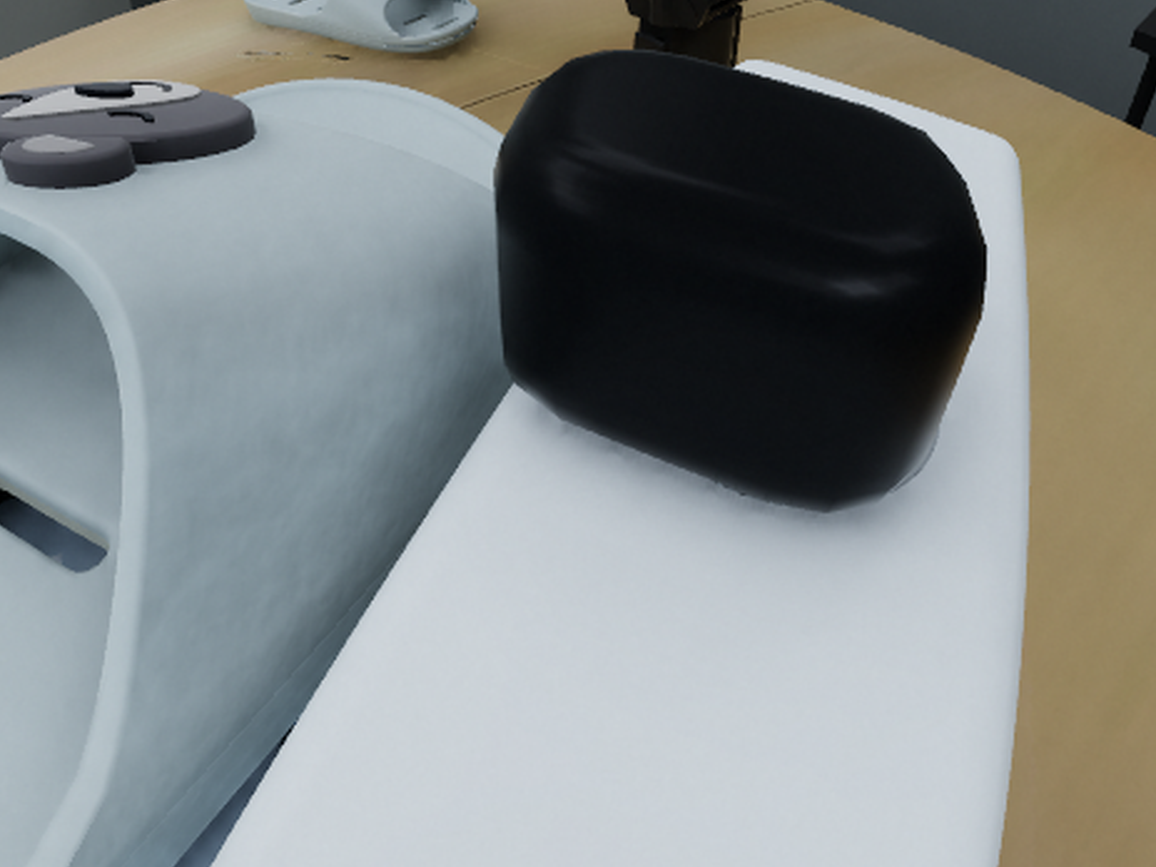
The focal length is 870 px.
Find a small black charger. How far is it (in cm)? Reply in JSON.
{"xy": [753, 222], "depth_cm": 5.8}
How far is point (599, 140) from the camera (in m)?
0.065
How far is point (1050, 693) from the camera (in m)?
0.256
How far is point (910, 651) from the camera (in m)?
0.062
